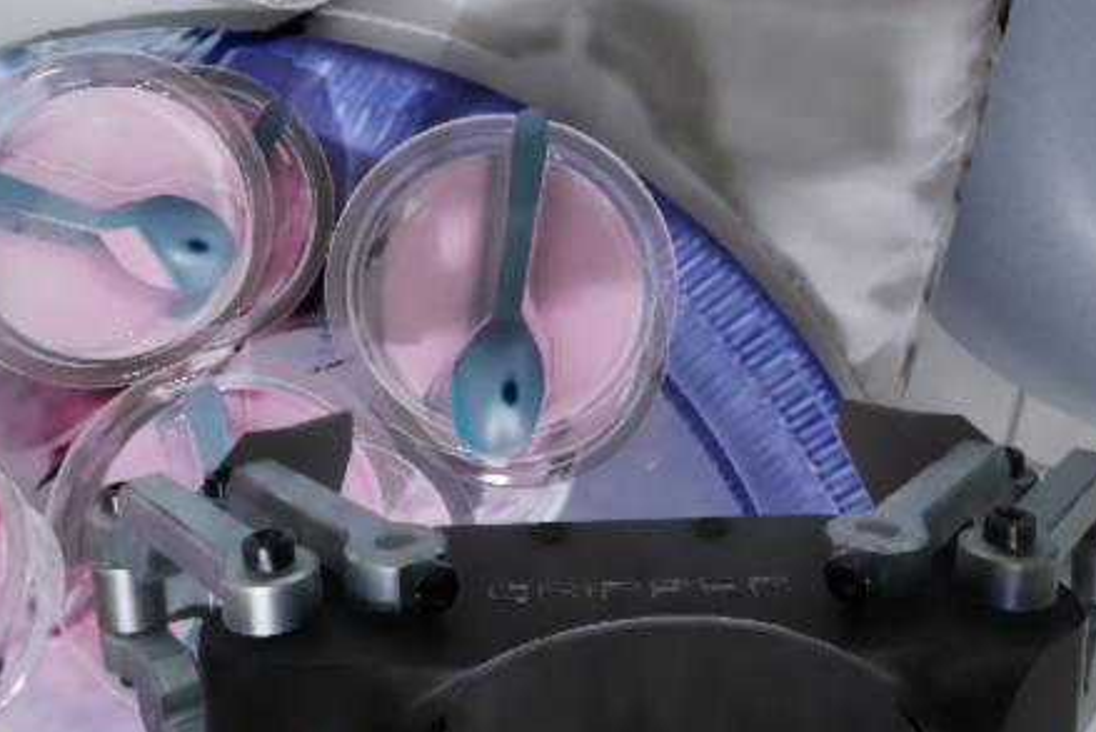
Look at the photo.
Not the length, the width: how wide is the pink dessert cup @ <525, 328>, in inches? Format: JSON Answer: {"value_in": 3}
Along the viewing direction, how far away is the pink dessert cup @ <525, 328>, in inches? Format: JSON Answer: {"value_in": 10}
